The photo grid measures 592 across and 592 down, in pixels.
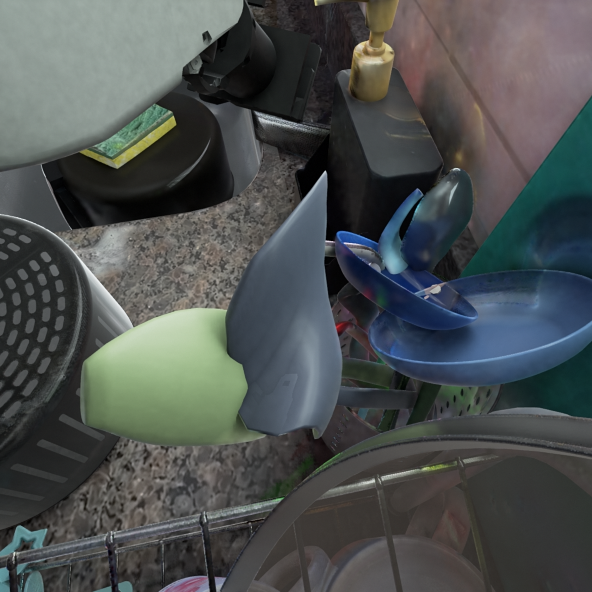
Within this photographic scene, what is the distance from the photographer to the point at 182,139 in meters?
0.55

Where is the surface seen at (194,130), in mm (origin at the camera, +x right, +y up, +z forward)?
(-134, 220, 558)

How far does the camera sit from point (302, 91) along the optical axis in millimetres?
383

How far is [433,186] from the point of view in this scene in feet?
0.68

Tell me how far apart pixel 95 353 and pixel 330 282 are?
282mm

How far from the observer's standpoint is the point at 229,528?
10.76 inches

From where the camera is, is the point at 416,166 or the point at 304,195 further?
the point at 304,195

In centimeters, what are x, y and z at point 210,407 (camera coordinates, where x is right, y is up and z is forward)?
(-2.3, -3.0, 11.4)

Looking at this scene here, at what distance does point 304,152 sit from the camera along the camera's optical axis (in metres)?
0.47

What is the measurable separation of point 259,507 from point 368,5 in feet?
0.91

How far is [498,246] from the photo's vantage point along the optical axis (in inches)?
9.57

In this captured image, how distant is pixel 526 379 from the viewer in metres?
0.23

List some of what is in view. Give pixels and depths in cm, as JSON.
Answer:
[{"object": "wire dish rack", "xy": [140, 531], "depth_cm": 13.0}, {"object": "pointed blue-grey utensil", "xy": [290, 327], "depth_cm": 11.9}]

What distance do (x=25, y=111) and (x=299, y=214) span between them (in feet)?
0.48

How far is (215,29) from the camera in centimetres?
23.5

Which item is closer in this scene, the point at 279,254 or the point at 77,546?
the point at 279,254

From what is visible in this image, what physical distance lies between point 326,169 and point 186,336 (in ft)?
1.08

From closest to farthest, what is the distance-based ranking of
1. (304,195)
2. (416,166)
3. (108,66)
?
1. (108,66)
2. (416,166)
3. (304,195)
